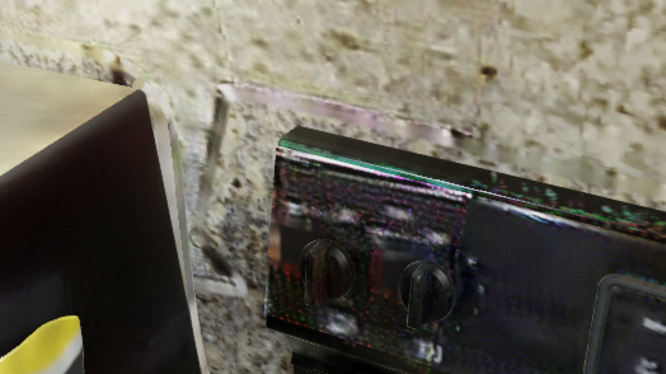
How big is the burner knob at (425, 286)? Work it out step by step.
True size ≈ 4.4 cm
Endpoints: (418, 261), (435, 321)
Apparent size = √((435 - 418)² + (321 - 261)²) = 62 px
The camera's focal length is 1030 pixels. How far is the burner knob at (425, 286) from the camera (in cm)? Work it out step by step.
Distance from the camera = focal length × true size / apparent size = 1030 × 4.4 / 62 = 73.1 cm
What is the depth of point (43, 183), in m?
0.739
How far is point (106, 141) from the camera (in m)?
0.787
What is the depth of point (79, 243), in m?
0.783
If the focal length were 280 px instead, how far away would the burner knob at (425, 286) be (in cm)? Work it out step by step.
Distance from the camera = focal length × true size / apparent size = 280 × 4.4 / 62 = 19.9 cm
